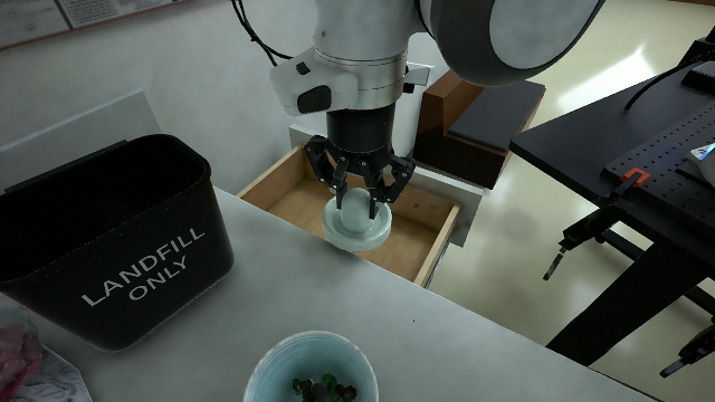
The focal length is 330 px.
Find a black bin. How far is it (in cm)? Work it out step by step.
Position in the image: (108, 214)
Edge pixels: (76, 159), (148, 333)
Apparent span = sqrt((148 - 76)^2 + (333 - 159)^2) = 188 px
Actual span ≈ 19.6 cm
Depth = focal length * actual span / apparent span = 330 * 19.6 / 188 = 34.4 cm
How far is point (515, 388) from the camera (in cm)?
34.6
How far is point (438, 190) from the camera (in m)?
0.659
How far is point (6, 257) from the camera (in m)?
0.309
